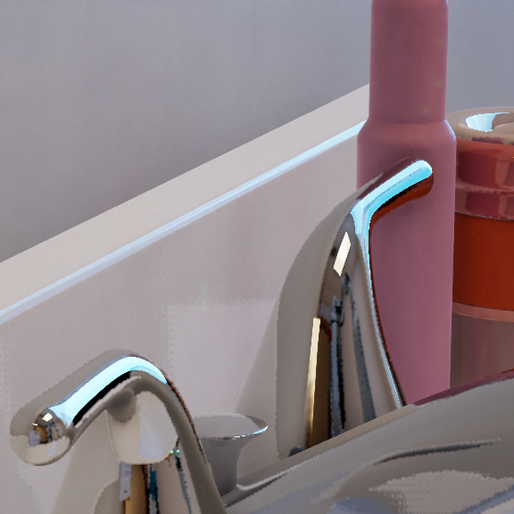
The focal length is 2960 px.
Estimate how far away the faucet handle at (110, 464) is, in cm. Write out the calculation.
True span ≈ 2.6 cm
Edge pixels: (56, 497), (190, 416)
Span in pixels = √((190 − 56)² + (497 − 416)²) = 157 px
Distance from the camera = focal length × true span ÷ span in pixels = 2960 × 2.6 ÷ 157 = 49.0 cm
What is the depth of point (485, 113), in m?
0.70
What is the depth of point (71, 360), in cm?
58.2
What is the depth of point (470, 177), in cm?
66.6
